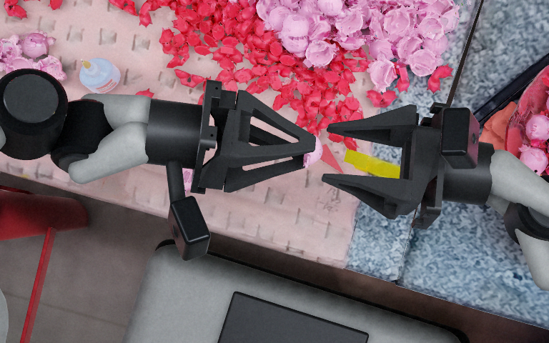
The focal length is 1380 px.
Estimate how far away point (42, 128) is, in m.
1.158
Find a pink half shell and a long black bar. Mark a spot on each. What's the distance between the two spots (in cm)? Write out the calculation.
Pink half shell: pixel (33, 46), depth: about 146.6 cm
Long black bar: pixel (528, 73), depth: about 143.4 cm
Gap in the image plane: about 52.1 cm
Depth gap = 146.6 - 143.4 = 3.2 cm
Total distance = sqrt(gap in the image plane^2 + depth gap^2) = sqrt(52.1^2 + 3.2^2) = 52.2 cm
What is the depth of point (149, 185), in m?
1.451
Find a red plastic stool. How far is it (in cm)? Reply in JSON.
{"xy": [36, 209], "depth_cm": 197.3}
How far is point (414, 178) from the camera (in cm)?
119.0
